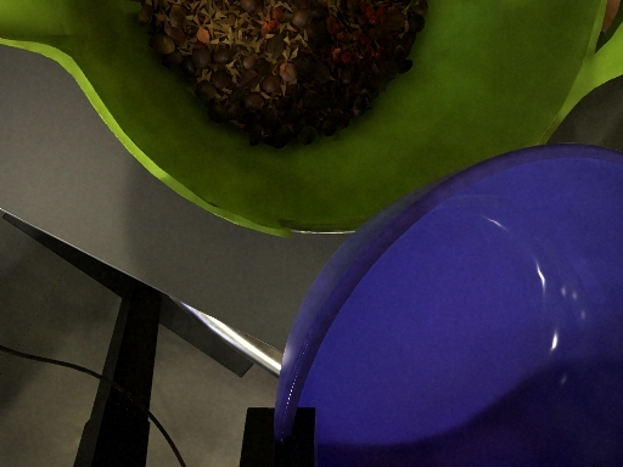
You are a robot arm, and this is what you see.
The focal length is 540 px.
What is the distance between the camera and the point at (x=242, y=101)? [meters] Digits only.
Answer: 0.24
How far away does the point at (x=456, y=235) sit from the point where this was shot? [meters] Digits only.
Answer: 0.17
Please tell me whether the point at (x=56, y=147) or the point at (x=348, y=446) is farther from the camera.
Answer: point at (x=56, y=147)
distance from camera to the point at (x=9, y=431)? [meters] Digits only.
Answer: 1.20
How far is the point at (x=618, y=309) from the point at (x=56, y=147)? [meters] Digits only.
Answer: 0.24
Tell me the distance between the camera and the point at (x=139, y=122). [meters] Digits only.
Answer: 0.19
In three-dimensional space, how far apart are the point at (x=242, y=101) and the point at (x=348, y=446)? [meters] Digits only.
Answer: 0.15
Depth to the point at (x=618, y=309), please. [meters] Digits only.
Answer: 0.18
